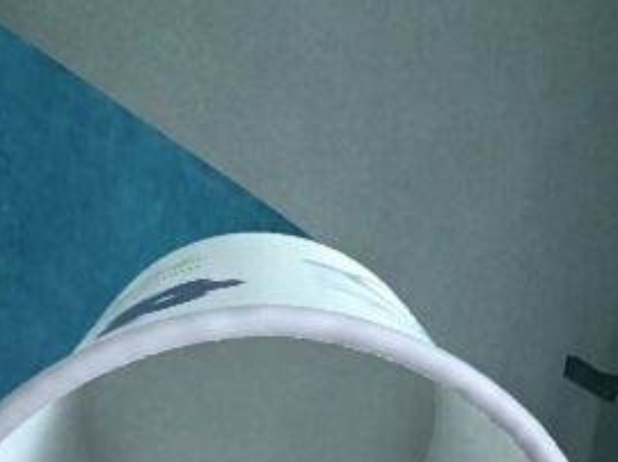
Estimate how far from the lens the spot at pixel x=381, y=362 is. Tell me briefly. About 19.7 cm.
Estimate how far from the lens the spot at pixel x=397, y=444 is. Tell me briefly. About 20.0 cm.
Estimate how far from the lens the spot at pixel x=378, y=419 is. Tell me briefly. About 19.9 cm.
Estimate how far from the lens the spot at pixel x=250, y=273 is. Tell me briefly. About 15.6 cm.
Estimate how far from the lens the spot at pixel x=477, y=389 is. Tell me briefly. About 11.8 cm.
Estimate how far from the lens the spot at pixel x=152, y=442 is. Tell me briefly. About 19.8 cm.
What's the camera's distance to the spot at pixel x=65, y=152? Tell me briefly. 57.7 cm or so.
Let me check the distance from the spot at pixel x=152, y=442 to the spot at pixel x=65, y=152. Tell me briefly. It comes to 39.3 cm.
